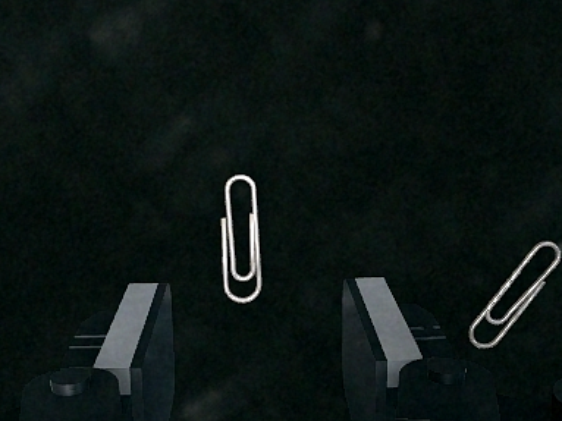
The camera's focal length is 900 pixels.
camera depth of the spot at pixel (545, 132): 19.4 centimetres
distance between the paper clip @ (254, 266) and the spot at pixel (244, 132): 2.9 centimetres
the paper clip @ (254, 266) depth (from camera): 19.7 centimetres
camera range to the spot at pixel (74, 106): 18.9 centimetres
